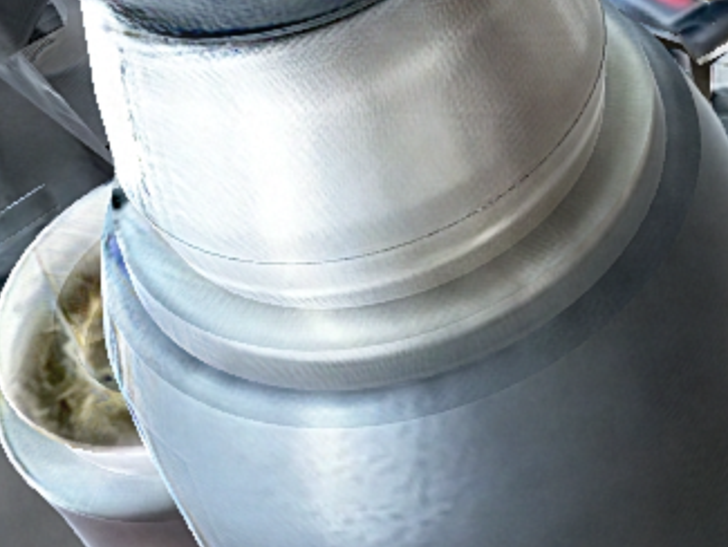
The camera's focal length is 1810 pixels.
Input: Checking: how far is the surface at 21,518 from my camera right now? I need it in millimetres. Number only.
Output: 537
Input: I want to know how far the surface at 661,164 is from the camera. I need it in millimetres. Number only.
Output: 231
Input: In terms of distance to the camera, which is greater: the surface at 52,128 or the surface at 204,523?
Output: surface at 52,128
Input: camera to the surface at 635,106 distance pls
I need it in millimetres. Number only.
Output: 230
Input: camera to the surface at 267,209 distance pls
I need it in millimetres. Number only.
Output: 208
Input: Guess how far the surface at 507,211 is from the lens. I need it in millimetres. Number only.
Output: 214
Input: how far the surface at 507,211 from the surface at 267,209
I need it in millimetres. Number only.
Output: 29
